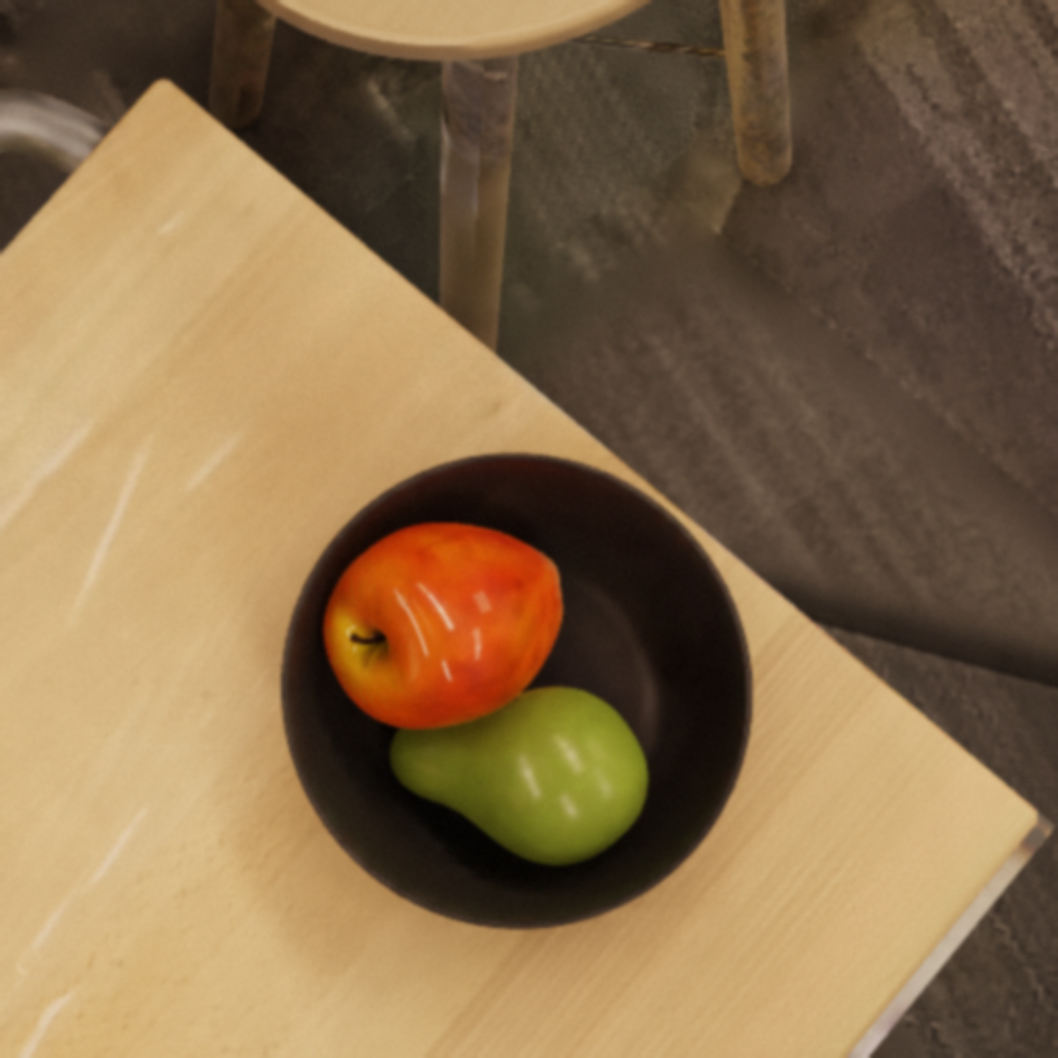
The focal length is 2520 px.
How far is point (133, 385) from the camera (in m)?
0.983
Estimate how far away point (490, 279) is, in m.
1.590
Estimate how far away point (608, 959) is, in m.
0.957
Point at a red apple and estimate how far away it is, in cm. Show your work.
Position in the image: (412, 614)
Edges: (324, 626), (559, 626)
Apparent size = 559 - 324 = 235 px
Actual size ~ 8.7 cm
Depth = focal length * actual size / apparent size = 2520 * 8.7 / 235 = 93.3 cm
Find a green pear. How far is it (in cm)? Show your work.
Position in the image: (532, 757)
Edges: (448, 806), (642, 750)
Apparent size = sqrt((642 - 448)**2 + (806 - 750)**2) = 202 px
Actual size ~ 7.6 cm
Depth = focal length * actual size / apparent size = 2520 * 7.6 / 202 = 94.8 cm
